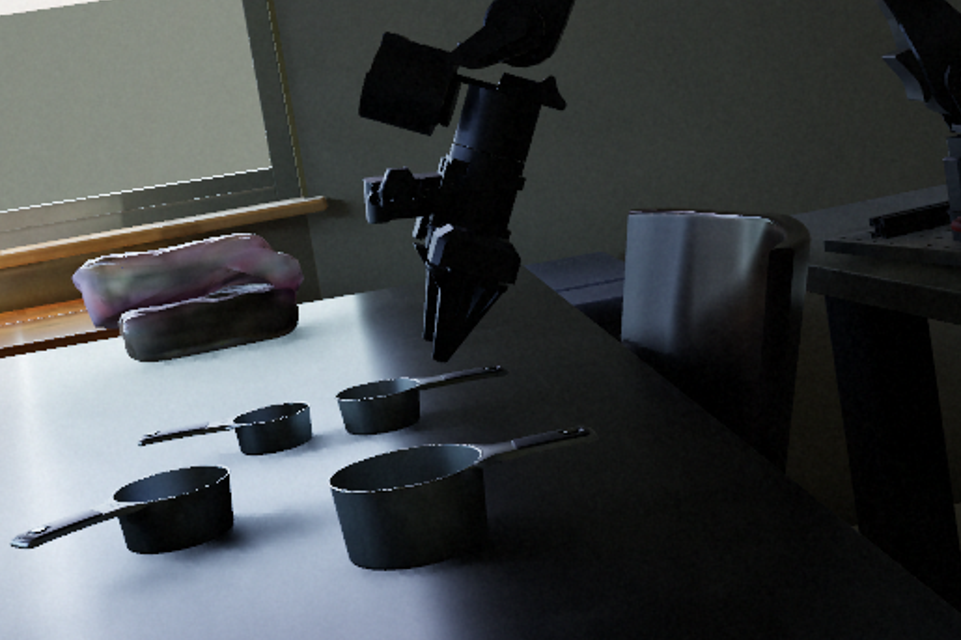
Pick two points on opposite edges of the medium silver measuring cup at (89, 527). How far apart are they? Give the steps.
True size ~ 13.1 cm
Opposite edges: (9, 543), (231, 499)
Size in the image = sqrt((231 - 9)**2 + (543 - 499)**2) = 226 px
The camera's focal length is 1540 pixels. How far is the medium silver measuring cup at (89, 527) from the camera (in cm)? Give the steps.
Depth = focal length * true size / size in the image = 1540 * 13.1 / 226 = 89.3 cm
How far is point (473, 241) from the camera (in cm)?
107.4
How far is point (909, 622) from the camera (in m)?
0.643
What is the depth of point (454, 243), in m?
1.072
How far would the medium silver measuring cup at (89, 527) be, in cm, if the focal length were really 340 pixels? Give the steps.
Depth = focal length * true size / size in the image = 340 * 13.1 / 226 = 19.7 cm
